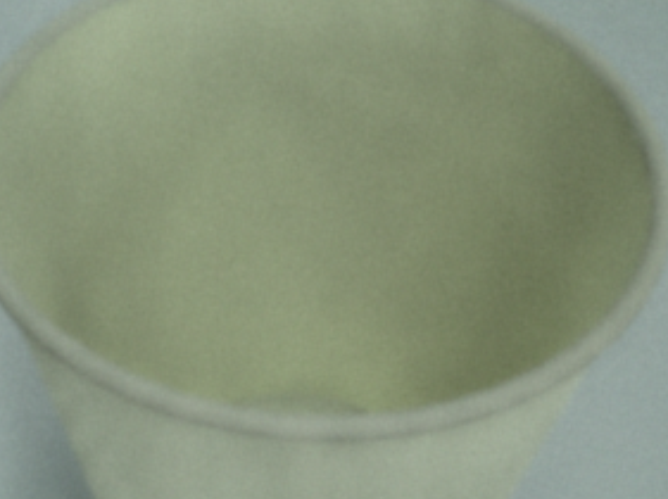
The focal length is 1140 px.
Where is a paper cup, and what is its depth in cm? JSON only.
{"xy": [288, 139], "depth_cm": 16.1}
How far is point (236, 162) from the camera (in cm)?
16.2
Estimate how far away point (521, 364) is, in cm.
15.4
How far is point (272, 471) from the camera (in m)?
0.10
